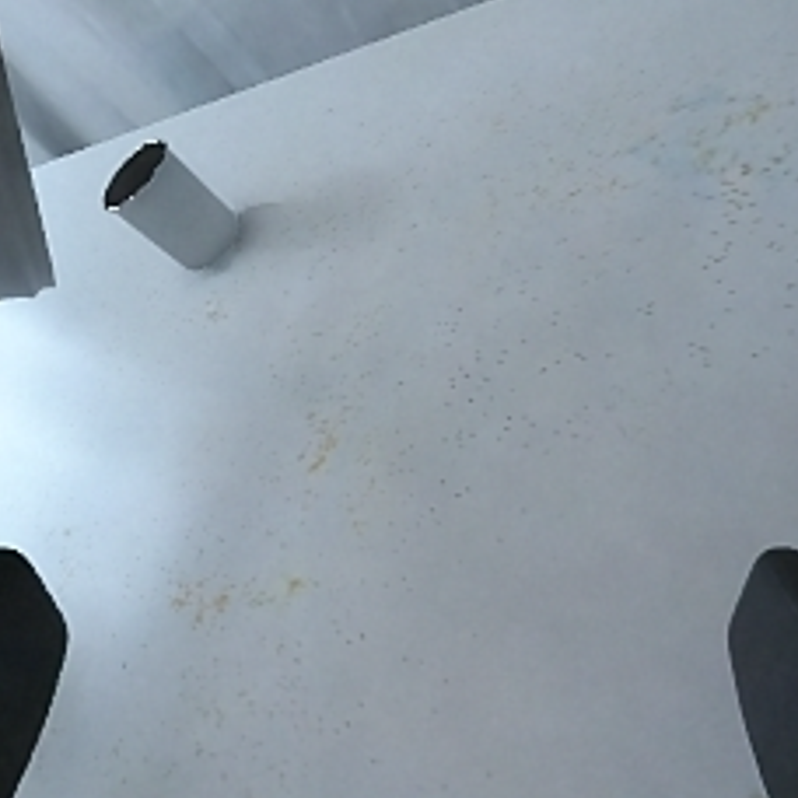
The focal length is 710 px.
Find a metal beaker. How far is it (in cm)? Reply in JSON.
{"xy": [173, 201], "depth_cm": 54.0}
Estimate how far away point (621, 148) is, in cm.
39.9
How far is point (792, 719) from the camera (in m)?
0.086
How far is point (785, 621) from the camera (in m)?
0.087
